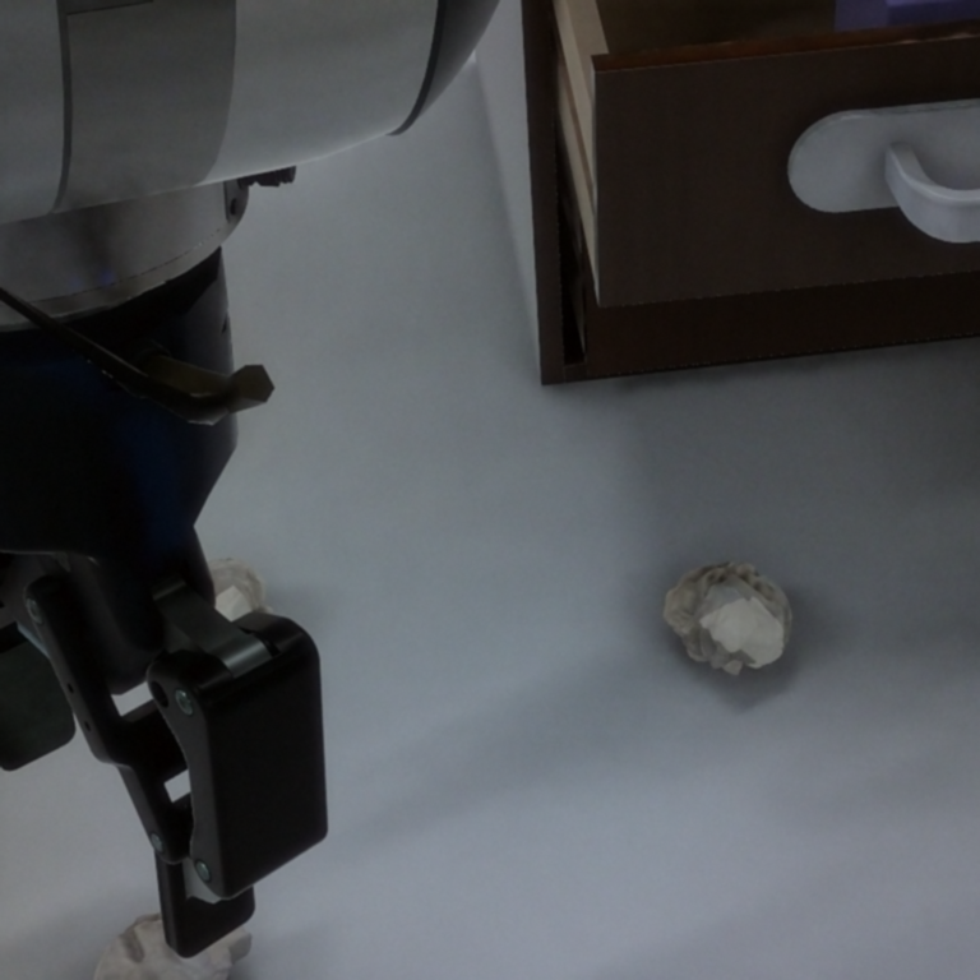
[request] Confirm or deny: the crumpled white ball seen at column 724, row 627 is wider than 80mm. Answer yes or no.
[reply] no
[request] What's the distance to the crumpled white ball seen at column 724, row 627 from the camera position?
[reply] 560mm
